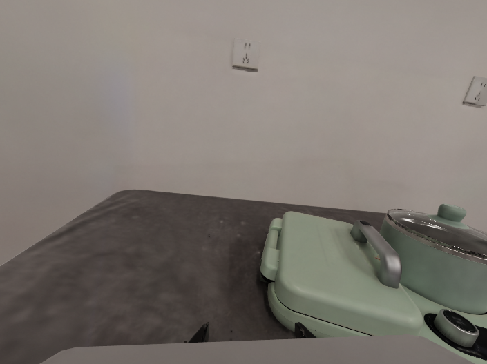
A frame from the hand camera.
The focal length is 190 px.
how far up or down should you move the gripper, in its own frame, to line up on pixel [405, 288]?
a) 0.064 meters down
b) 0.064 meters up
a

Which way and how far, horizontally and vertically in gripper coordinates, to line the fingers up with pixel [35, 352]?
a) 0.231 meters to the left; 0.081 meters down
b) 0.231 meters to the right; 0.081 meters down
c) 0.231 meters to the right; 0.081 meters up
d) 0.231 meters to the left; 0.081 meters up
a

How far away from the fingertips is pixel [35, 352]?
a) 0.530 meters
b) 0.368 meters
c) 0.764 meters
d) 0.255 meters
d

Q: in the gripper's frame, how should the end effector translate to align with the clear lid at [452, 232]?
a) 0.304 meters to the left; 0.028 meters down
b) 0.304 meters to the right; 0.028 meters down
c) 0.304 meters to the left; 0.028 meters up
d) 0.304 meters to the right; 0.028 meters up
d

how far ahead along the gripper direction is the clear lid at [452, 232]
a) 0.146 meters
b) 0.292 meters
a

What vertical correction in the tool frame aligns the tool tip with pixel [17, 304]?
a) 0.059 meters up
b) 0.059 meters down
b

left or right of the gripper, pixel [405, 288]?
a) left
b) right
b

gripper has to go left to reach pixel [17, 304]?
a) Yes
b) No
a

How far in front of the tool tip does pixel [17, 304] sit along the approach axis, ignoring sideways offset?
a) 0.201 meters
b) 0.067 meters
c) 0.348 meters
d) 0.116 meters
d

